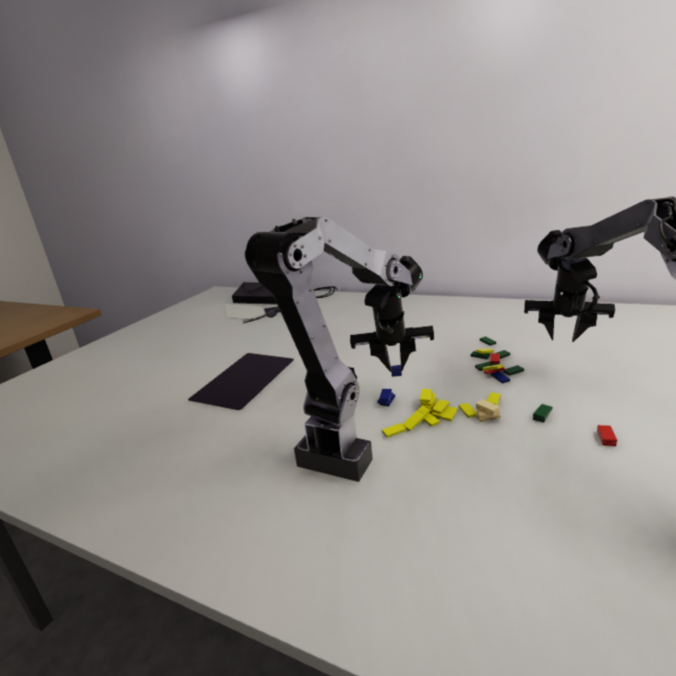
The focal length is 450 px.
Is the surface at (547, 127) in excess of 260 cm from the lens? -> no
Give me the direct distance from the surface at (499, 256) to the mat at (236, 382). (in centimeters) Leave out the unit. -> 91.4
depth from camera for the mat at (236, 382)
(in centimeters) Leave out the unit. -> 112.5
